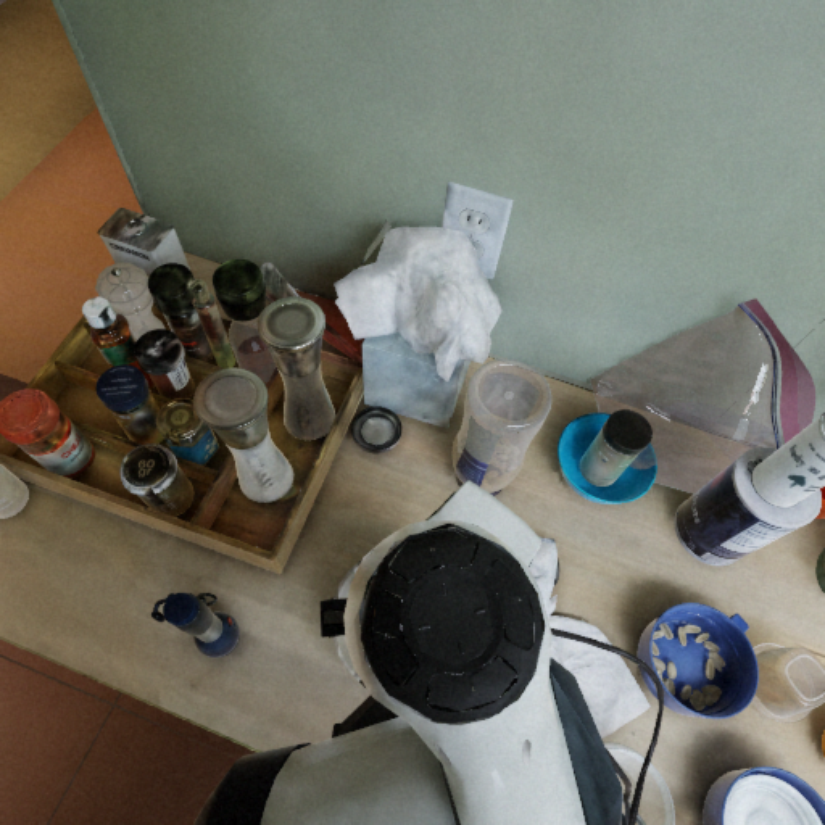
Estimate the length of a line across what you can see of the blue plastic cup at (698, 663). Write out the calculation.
Actual size ≈ 10.8 cm
Edge pixels: (698, 602), (698, 717)
Size in the image = 717 - 602 = 115 px
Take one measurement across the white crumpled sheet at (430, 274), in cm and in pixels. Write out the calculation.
Actual size ≈ 12.3 cm
Edge pixels: (403, 336), (451, 230)
Size in the image = √((451 - 403)² + (336 - 230)²) = 116 px
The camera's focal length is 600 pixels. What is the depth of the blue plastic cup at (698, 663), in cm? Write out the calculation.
Distance = focal length · actual size / size in the image = 600 · 10.8 / 115 = 56.3 cm
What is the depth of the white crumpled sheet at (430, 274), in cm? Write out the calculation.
Distance = focal length · actual size / size in the image = 600 · 12.3 / 116 = 63.6 cm
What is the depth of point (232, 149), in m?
0.685
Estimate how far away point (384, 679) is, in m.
0.214
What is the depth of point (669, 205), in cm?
55.3
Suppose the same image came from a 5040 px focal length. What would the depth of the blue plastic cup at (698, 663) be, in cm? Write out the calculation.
Distance = focal length · actual size / size in the image = 5040 · 10.8 / 115 = 473.3 cm
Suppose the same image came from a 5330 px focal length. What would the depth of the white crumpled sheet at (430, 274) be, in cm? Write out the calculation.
Distance = focal length · actual size / size in the image = 5330 · 12.3 / 116 = 565.2 cm
